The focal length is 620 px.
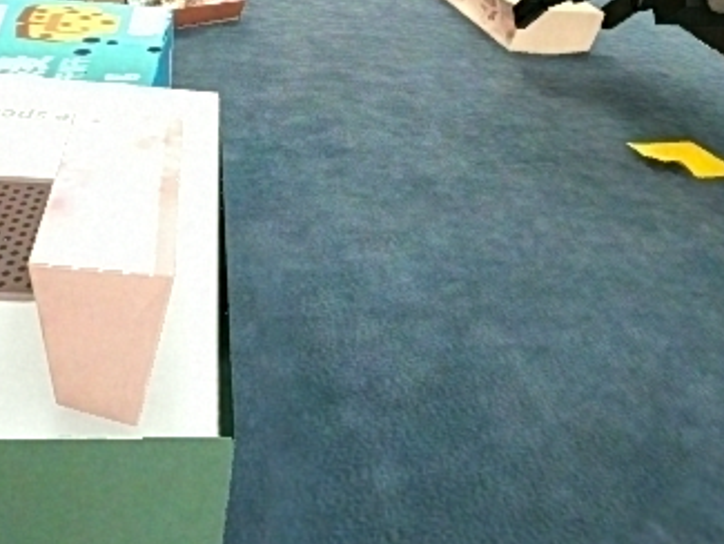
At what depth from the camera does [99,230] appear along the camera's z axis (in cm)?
10.6

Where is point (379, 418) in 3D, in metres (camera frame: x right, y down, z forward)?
(0.005, 0.058, 0.256)

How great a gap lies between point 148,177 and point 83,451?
0.057 meters

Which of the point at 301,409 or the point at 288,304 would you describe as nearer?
the point at 301,409

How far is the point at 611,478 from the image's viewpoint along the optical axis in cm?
25.9

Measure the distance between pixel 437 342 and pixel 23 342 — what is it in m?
0.197

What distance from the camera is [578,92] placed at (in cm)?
55.4

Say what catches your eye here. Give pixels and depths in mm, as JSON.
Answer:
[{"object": "small box", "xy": [101, 239], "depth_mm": 105}, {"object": "yellow paper note", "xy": [716, 166], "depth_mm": 484}]

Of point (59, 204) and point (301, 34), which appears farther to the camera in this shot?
point (301, 34)

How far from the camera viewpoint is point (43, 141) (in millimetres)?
192

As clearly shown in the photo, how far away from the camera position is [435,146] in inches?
17.30

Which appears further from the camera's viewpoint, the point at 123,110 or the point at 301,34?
the point at 301,34

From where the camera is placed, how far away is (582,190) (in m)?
0.426

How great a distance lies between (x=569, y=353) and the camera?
0.307 meters

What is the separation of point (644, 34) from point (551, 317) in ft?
1.706

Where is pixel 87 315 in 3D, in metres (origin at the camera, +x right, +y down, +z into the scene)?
(-0.049, 0.008, 0.106)

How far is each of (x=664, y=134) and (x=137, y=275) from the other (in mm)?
504

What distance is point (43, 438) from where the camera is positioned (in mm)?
116
